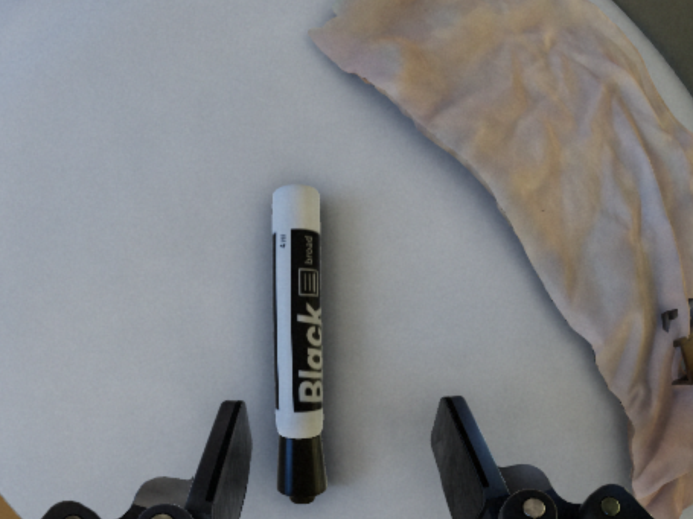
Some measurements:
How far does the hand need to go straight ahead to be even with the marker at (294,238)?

4 cm more.

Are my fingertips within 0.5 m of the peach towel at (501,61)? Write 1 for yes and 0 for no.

1

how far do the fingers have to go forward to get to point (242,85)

10 cm ahead.

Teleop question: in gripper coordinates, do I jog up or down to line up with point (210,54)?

In the gripper's frame, the vertical direction toward point (210,54) is up.

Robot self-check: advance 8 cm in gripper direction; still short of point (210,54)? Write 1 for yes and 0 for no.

1

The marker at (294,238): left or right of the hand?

Left, judging by the image.

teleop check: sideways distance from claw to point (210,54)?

Around 7 cm to the left.

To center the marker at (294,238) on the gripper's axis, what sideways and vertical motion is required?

It's 2 cm to the left and 4 cm up.

